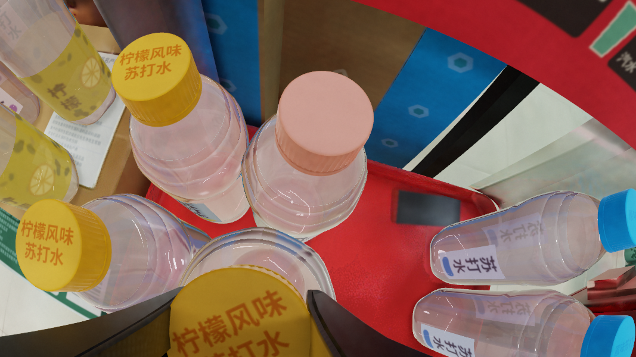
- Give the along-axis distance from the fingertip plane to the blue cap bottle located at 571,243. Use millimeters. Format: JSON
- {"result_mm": 33}
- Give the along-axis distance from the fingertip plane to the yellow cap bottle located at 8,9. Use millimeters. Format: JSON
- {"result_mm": 56}
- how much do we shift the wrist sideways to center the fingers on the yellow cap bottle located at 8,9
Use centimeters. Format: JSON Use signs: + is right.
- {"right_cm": -13.7}
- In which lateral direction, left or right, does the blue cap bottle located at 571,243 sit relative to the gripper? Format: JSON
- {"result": "right"}
